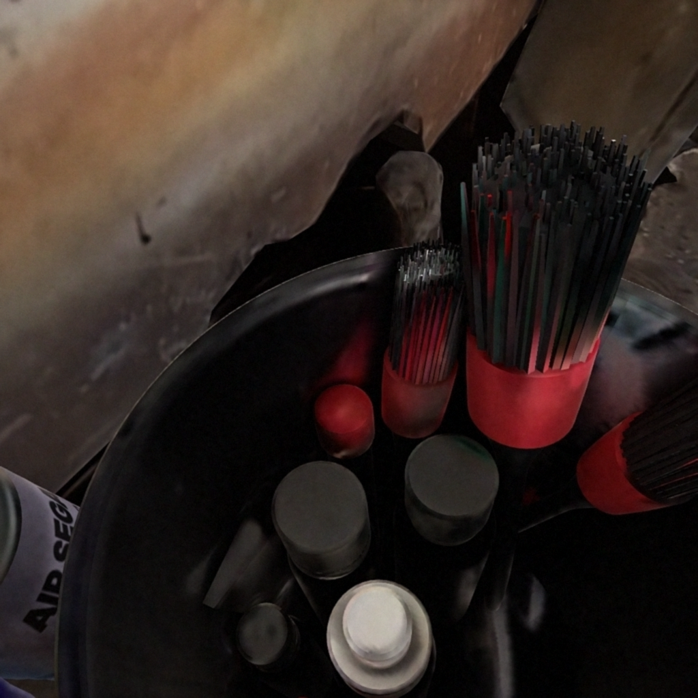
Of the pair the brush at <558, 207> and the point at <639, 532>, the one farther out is the point at <639, 532>.
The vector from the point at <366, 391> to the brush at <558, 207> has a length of 110 mm.
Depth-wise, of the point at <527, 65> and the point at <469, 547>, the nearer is the point at <469, 547>.
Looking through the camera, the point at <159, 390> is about 149 mm away.
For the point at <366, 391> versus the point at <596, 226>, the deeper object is the point at <366, 391>.
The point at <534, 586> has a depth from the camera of 287 mm.
